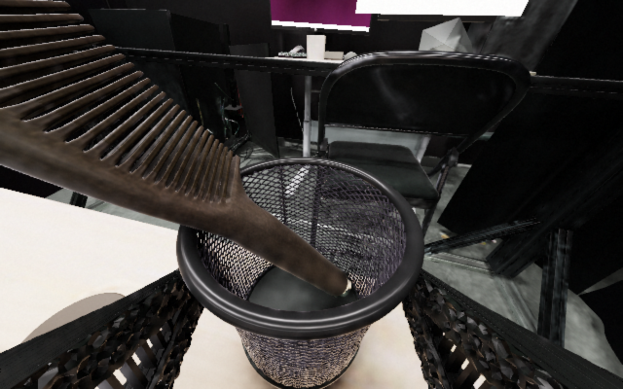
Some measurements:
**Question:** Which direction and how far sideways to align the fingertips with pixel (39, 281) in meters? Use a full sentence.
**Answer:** To line the gripper up with pixel (39, 281), it needs to move 0.206 meters to the left.

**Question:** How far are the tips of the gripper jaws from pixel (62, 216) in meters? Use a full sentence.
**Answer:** The gap from the gripper tips to pixel (62, 216) is around 0.281 meters.

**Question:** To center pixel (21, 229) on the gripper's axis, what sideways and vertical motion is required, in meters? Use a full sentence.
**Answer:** The alignment correction needed for pixel (21, 229) in the end effector's frame is 0.278 meters to the left and 0.038 meters down.

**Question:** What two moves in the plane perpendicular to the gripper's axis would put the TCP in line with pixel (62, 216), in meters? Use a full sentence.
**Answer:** The alignment correction needed for pixel (62, 216) in the end effector's frame is 0.260 meters to the left and 0.034 meters down.

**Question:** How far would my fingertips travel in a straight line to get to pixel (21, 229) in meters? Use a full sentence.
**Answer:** The gap between the jaw tips and pixel (21, 229) is about 0.293 meters.

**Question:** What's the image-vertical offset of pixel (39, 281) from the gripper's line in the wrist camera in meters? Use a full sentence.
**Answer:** Viewed through the wrist-mounted camera, pixel (39, 281) is displaced vertically from the gripper's boresight by 0.050 meters down.

